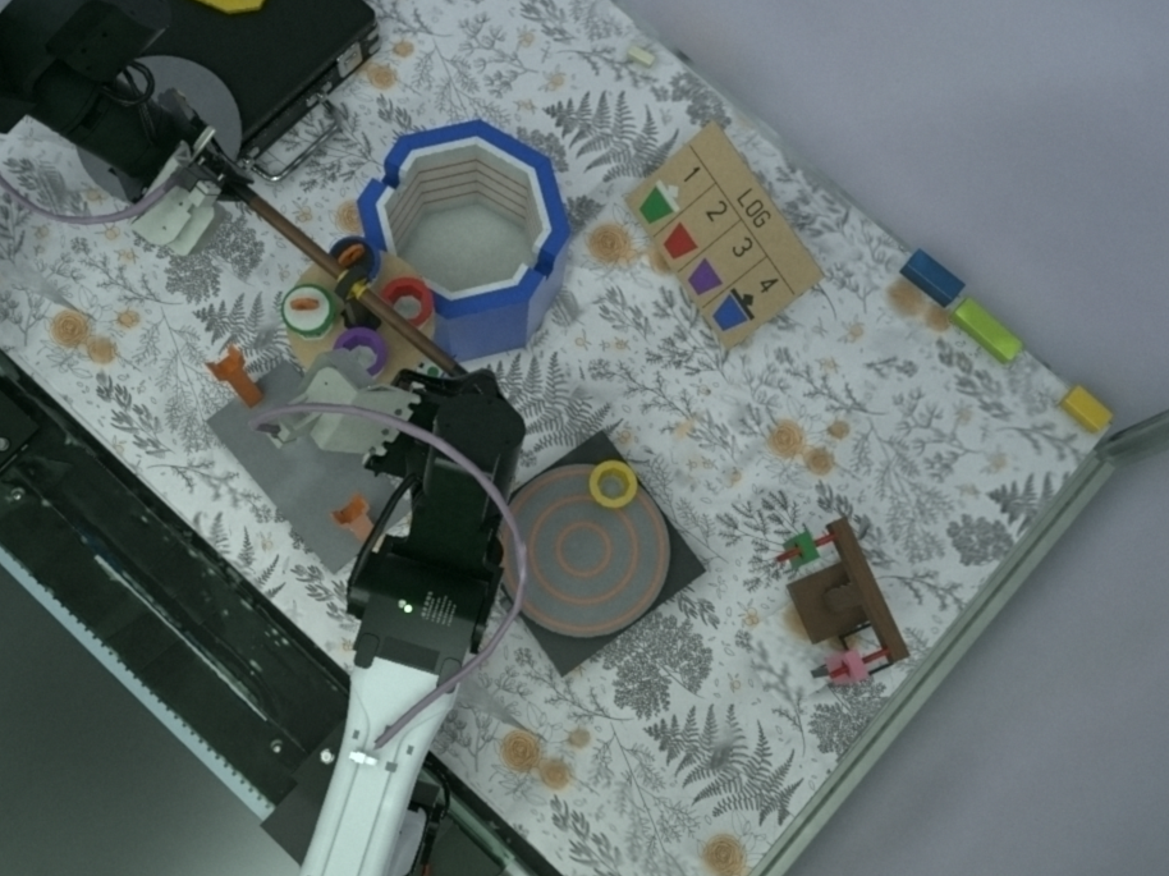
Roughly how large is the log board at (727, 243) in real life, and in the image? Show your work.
Physical span ~ 19.7 cm
Edge pixels: (668, 159), (777, 314)
Apparent span = sqrt((777 - 668)**2 + (314 - 159)**2) = 189 px
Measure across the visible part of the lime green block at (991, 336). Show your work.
Physical span ~ 7.7 cm
Edge pixels: (957, 306), (1014, 355)
Apparent span = sqrt((1014 - 957)**2 + (355 - 306)**2) = 75 px
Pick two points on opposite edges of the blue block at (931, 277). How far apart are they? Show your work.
Physical span ~ 6.3 cm
Edge pixels: (908, 259), (956, 297)
Apparent span = sqrt((956 - 908)**2 + (297 - 259)**2) = 61 px
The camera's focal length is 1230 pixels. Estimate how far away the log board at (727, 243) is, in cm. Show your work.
Distance from the camera = focal length * physical span / apparent span = 1230 * 19.7 / 189 = 128.2 cm
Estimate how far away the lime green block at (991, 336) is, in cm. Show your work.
Distance from the camera = focal length * physical span / apparent span = 1230 * 7.7 / 75 = 126.3 cm
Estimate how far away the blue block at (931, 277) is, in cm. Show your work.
Distance from the camera = focal length * physical span / apparent span = 1230 * 6.3 / 61 = 127.0 cm
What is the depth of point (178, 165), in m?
0.830
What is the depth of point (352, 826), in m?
0.716
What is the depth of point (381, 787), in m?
0.722
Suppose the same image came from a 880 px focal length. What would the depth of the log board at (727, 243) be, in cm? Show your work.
Distance from the camera = focal length * physical span / apparent span = 880 * 19.7 / 189 = 91.7 cm
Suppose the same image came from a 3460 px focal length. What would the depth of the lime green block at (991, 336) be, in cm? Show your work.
Distance from the camera = focal length * physical span / apparent span = 3460 * 7.7 / 75 = 355.2 cm
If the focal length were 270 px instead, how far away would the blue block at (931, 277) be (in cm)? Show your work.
Distance from the camera = focal length * physical span / apparent span = 270 * 6.3 / 61 = 27.9 cm
